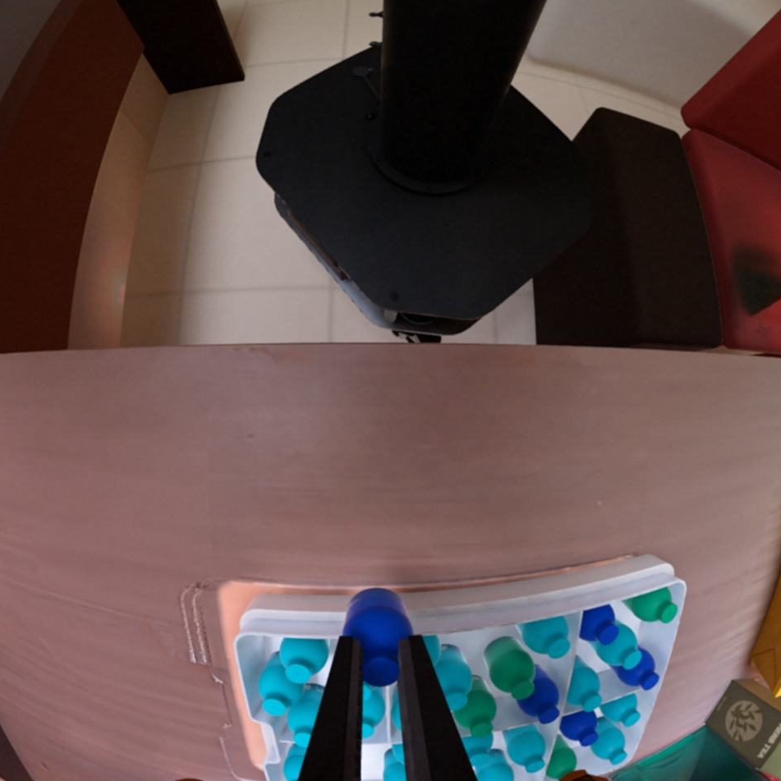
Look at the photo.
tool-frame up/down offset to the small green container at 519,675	Down by 0.059 m.
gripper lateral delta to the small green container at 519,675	Right by 0.074 m.
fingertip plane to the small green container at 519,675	0.058 m.
